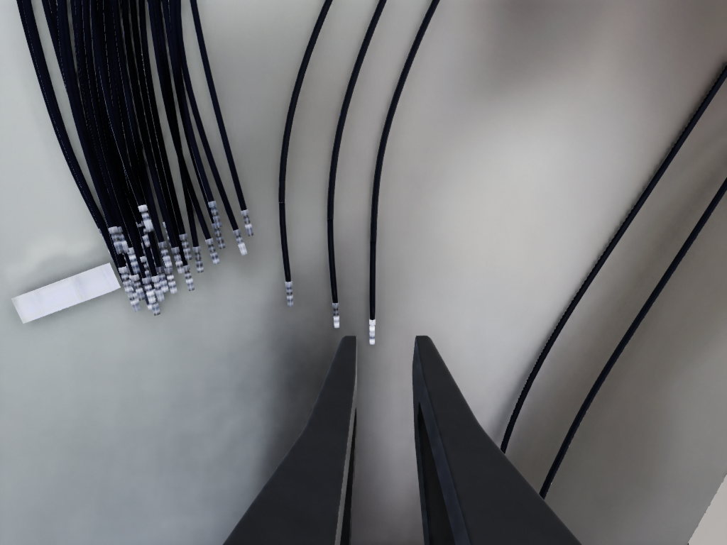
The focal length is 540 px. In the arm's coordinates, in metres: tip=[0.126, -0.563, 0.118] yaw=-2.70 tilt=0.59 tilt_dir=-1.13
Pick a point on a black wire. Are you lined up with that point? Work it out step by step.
Black wire: at (372, 280)
Spot straight below the gripper: (381, 318)
Offset right in the picture: about -0.003 m
Offset up in the picture: about 0.012 m
Picture right, in the arm's axes = (cos(yaw), sin(yaw)) = (cos(-2.70), sin(-2.70)) = (-0.904, -0.427)
Picture up, in the arm's axes = (-sin(yaw), cos(yaw)) = (0.427, -0.904)
Move = offset right * picture right + offset up * picture up = -0.003 * (-0.904, -0.427) + 0.012 * (0.427, -0.904) = (0.008, -0.010) m
New position = tip + move = (0.126, -0.563) + (0.008, -0.010) = (0.134, -0.573) m
Length of the move = sqrt(0.008^2 + (-0.010)^2) = 0.013 m
Lined up (within 0.02 m)? 0.013 < 0.02, so yes
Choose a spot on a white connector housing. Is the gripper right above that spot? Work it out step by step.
White connector housing: at (28, 304)
Spot straight below the gripper: (381, 318)
Offset right in the picture: about -0.101 m
Offset up in the picture: about 0.007 m
Picture right, in the arm's axes = (cos(yaw), sin(yaw)) = (cos(-2.70), sin(-2.70)) = (-0.904, -0.427)
Picture up, in the arm's axes = (-sin(yaw), cos(yaw)) = (0.427, -0.904)
Move = offset right * picture right + offset up * picture up = -0.101 * (-0.904, -0.427) + 0.007 * (0.427, -0.904) = (0.094, 0.037) m
New position = tip + move = (0.126, -0.563) + (0.094, 0.037) = (0.220, -0.526) m
Length of the move = sqrt(0.094^2 + 0.037^2) = 0.101 m
Lined up (within 0.02 m)? 0.101 >= 0.02, so no
